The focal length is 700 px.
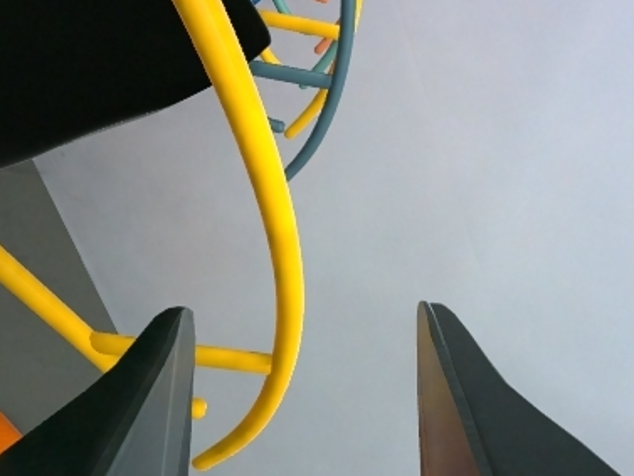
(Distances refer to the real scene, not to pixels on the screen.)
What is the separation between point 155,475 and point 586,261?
58.8cm

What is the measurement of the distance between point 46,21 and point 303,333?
0.489m

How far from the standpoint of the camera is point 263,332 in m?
0.761

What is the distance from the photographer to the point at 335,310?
0.725 metres

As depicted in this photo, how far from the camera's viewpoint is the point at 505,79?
597 mm

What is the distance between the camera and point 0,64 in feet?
1.051

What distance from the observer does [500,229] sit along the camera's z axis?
645 mm

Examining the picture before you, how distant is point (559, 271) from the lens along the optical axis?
2.108 ft

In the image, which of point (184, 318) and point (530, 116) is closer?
point (184, 318)

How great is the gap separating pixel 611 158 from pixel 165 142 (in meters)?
0.426

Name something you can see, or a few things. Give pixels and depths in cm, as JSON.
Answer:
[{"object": "empty yellow hanger", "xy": [221, 37], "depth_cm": 12.5}, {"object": "dark blue hanger", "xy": [342, 58], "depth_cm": 32.6}]

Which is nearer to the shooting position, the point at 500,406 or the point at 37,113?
the point at 500,406

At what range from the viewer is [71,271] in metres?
0.779

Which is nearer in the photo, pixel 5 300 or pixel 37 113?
pixel 37 113

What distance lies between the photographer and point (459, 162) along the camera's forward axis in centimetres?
63.4

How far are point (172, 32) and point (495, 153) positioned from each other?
0.379 meters

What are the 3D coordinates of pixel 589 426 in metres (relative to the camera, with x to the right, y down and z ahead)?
(0.272, 0.188, 0.688)

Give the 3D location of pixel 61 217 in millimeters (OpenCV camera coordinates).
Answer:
(-286, -23, 791)
